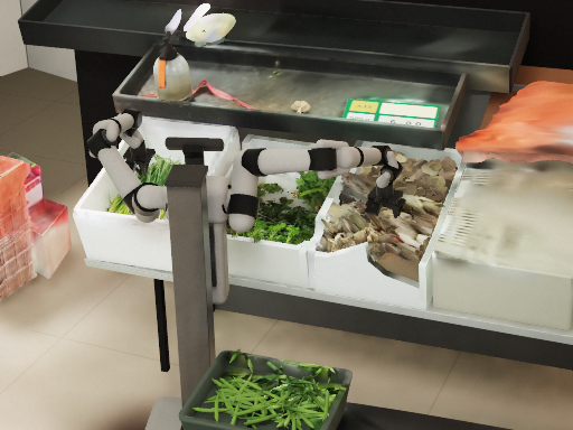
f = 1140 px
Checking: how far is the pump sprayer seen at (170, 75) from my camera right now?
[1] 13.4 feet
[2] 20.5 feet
1
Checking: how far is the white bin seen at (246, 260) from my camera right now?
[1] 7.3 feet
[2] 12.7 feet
2
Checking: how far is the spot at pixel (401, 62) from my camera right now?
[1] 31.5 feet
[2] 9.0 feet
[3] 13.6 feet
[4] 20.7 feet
3
